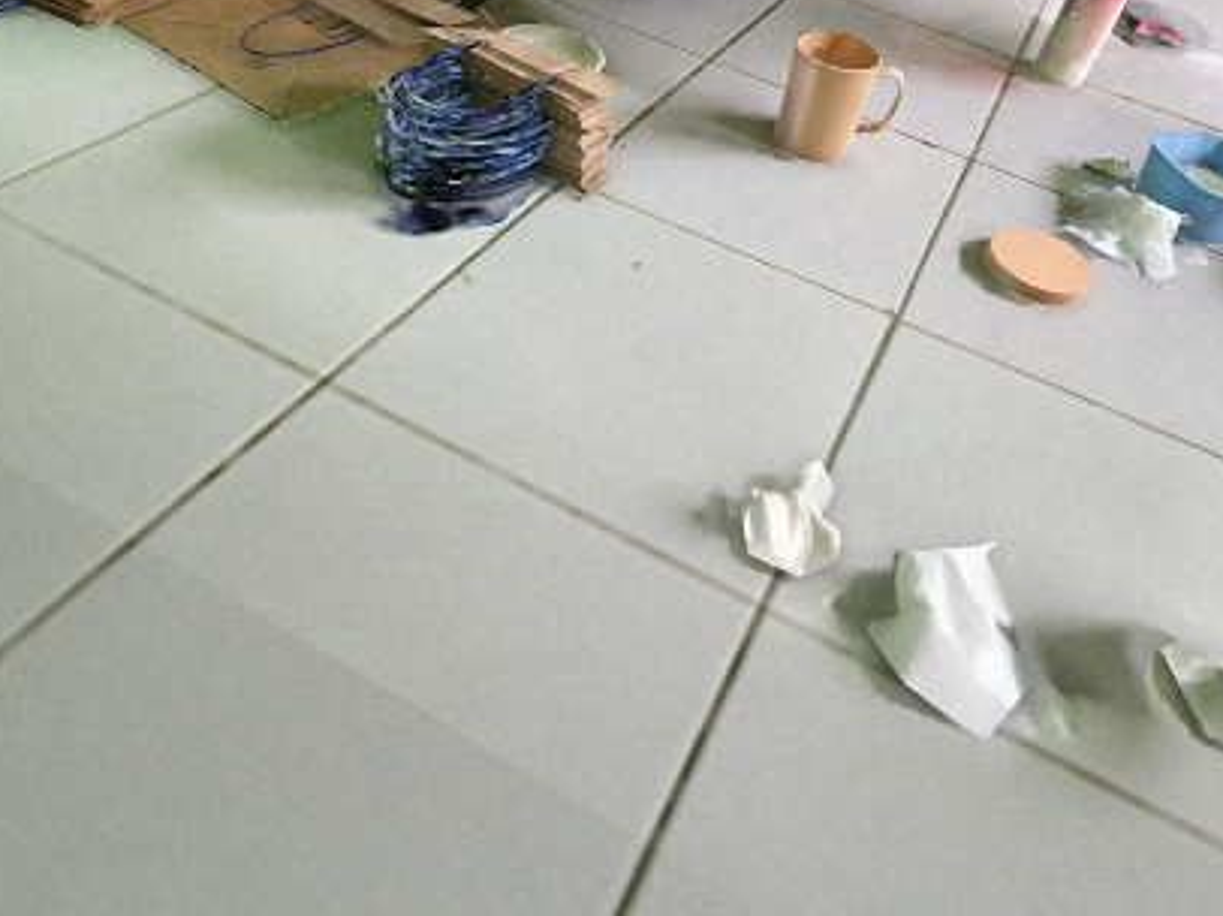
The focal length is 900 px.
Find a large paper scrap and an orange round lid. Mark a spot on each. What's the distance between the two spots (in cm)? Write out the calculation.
Large paper scrap: at (935, 646), depth ≈ 49.2 cm
Orange round lid: at (1061, 272), depth ≈ 79.0 cm
Gap across the image ≈ 29.3 cm
Depth gap = 79.0 - 49.2 = 29.8 cm
Straight-line distance = √(gap across the image² + depth gap²) = √(29.3² + 29.8²) = 41.8 cm
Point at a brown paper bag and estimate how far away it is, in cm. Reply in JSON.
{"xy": [317, 73], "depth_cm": 82.9}
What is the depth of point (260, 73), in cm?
81.1
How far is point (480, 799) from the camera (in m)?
0.41
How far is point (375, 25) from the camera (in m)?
0.91
